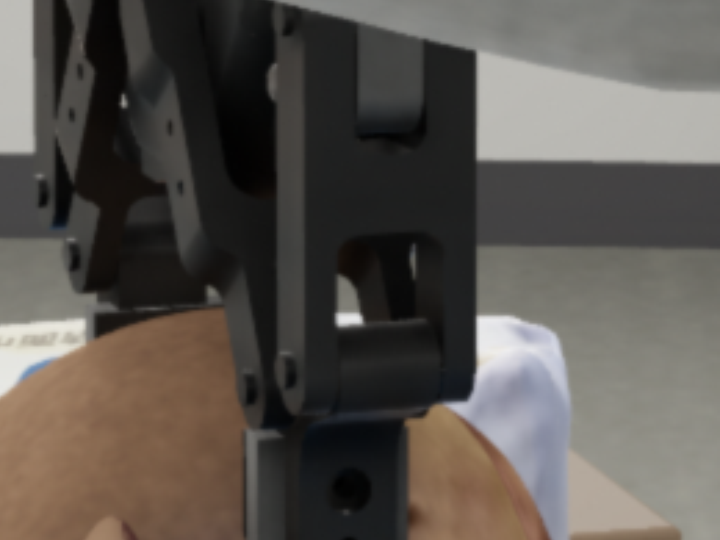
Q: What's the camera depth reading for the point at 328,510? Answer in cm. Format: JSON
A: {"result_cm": 74.9}
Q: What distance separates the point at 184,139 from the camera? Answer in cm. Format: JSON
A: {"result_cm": 75.4}
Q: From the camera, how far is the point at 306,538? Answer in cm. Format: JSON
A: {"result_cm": 74.9}
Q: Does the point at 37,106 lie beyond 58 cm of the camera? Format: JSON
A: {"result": true}
